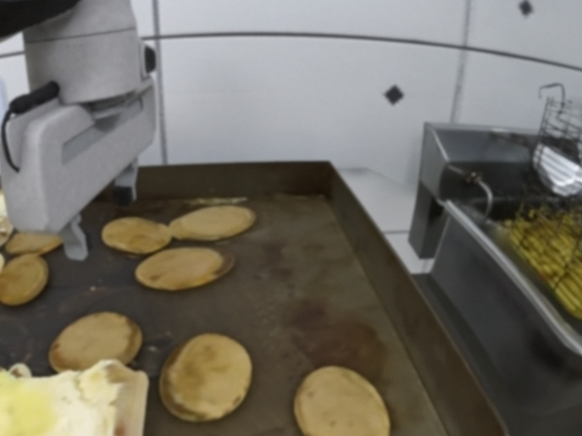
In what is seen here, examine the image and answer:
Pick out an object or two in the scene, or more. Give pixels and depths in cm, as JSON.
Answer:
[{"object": "oval food disc", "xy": [206, 268], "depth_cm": 44.2}]

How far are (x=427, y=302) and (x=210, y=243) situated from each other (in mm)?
270

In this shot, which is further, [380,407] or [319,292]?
[319,292]

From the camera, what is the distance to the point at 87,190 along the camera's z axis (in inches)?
11.09

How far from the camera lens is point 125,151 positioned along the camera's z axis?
34.1 centimetres

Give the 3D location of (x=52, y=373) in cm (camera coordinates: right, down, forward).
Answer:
(-19.6, 13.2, 30.3)

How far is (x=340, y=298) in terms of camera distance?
1.416ft

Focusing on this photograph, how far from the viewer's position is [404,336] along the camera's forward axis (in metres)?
0.374

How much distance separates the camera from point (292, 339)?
37.5cm

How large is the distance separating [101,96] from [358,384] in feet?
0.943

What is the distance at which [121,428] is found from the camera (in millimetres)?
236

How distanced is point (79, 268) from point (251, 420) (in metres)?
0.270

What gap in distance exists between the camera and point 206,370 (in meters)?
0.320

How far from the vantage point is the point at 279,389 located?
32.2cm

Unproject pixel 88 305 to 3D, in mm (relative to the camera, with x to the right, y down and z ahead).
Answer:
(-199, 87, 386)

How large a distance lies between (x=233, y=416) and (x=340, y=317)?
15.0cm

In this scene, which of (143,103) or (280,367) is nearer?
(280,367)

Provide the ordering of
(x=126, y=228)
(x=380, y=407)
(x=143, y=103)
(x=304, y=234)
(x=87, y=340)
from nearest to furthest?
(x=380, y=407)
(x=87, y=340)
(x=143, y=103)
(x=126, y=228)
(x=304, y=234)
